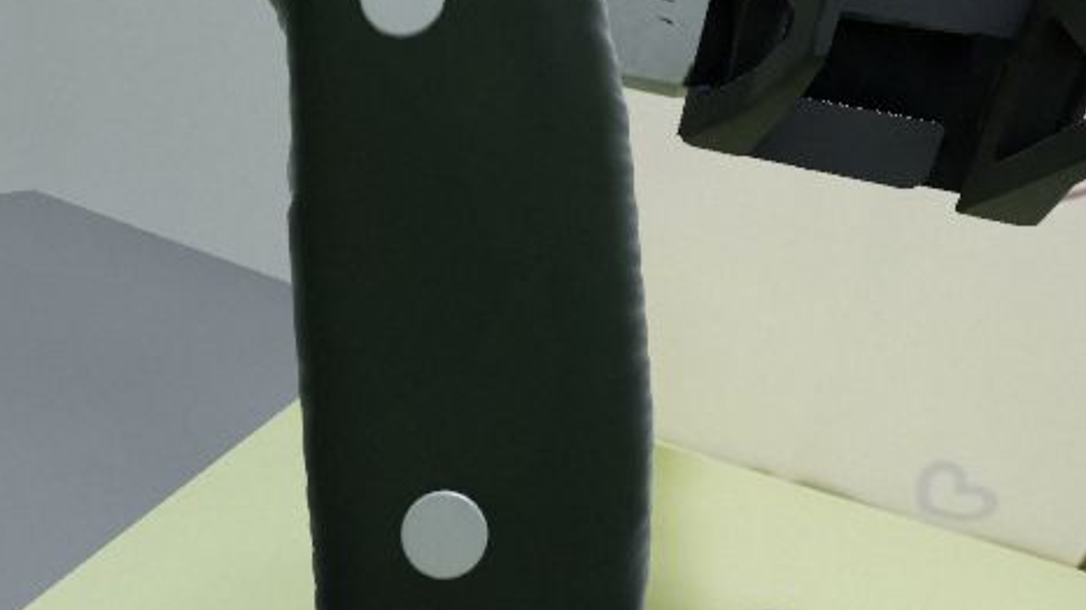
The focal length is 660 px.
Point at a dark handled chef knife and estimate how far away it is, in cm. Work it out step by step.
Pixel: (523, 268)
Opposite edges: (298, 384), (647, 344)
Apparent size = √((647 - 298)² + (384 - 344)²) = 351 px
Real size ≈ 3.1 cm
Distance from the camera = focal length × real size / apparent size = 660 × 3.1 / 351 = 5.8 cm
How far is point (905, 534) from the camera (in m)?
0.506
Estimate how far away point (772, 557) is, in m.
0.453
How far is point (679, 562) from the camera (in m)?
0.432
